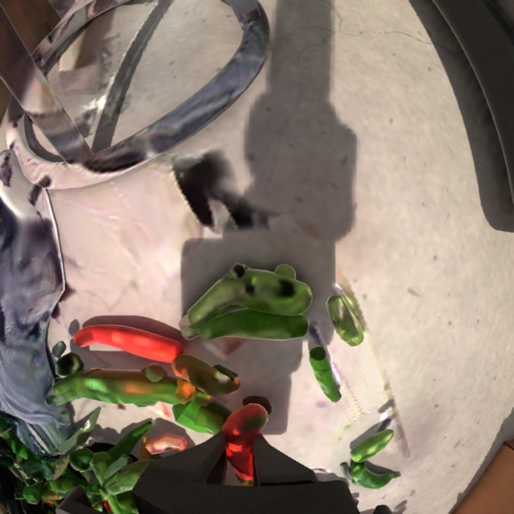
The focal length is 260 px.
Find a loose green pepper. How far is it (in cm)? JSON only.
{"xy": [250, 282], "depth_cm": 14.5}
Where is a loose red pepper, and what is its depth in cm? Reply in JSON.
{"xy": [258, 407], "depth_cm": 12.2}
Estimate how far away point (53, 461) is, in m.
0.134
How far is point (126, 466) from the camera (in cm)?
12.9
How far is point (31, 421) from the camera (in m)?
0.129
